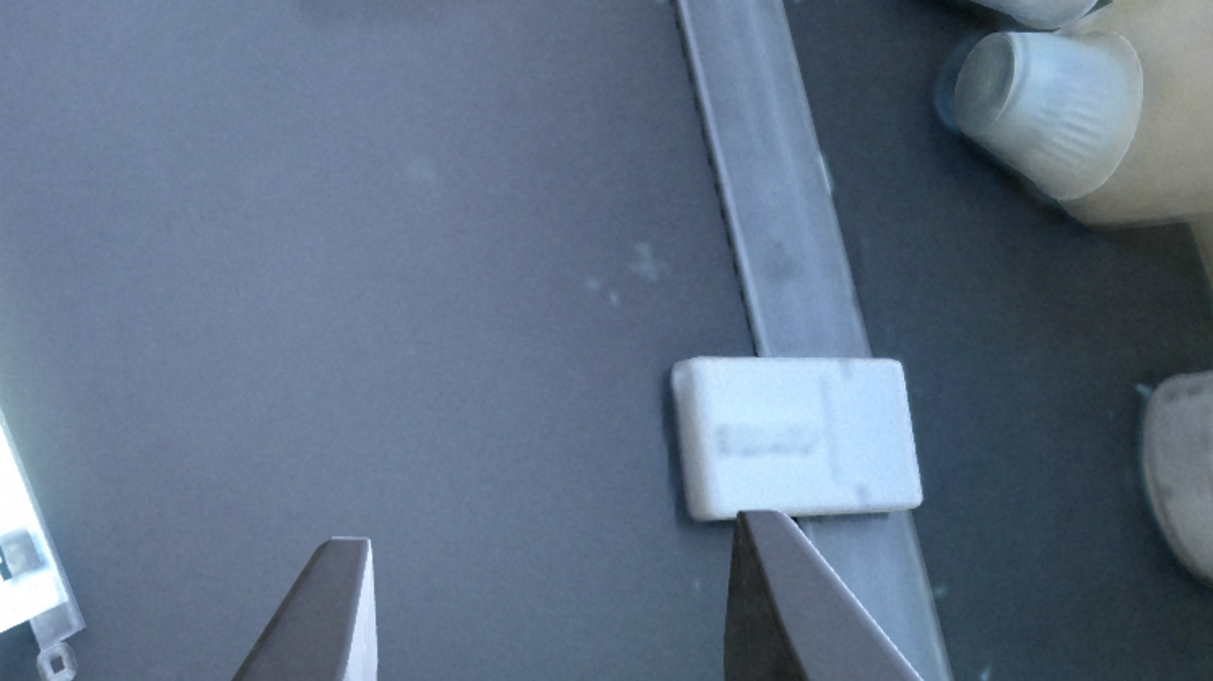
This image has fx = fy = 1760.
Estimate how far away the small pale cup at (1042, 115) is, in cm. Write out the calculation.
Real size ≈ 5.1 cm
Opposite edges: (954, 115), (1139, 115)
Size in the image = 1139 − 954 = 185 px
Depth = focal length × real size ÷ size in the image = 1760 × 5.1 ÷ 185 = 48.5 cm
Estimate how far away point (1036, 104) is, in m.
0.489
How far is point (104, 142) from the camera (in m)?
0.320
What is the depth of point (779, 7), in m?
0.468
